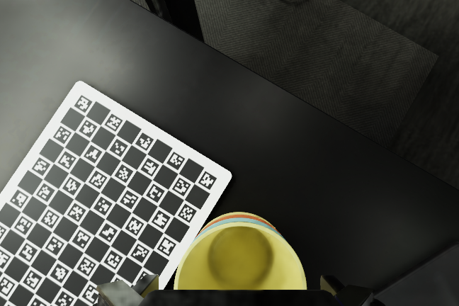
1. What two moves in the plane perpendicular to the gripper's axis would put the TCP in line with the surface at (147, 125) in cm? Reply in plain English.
Move 9.8 cm to the left and 11.7 cm up.
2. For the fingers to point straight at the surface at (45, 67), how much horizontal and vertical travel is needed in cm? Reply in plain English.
That's 21.7 cm to the left and 18.4 cm up.
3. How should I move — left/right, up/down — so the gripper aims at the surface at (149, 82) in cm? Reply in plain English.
Slide 9.9 cm to the left and 16.6 cm up.
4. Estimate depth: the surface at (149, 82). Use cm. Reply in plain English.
32.8 cm, roughly.
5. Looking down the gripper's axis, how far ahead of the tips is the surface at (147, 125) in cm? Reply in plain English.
14.2 cm or so.
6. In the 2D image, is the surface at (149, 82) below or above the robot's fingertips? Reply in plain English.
In the 2D image, the surface at (149, 82) is above the robot's fingertips.
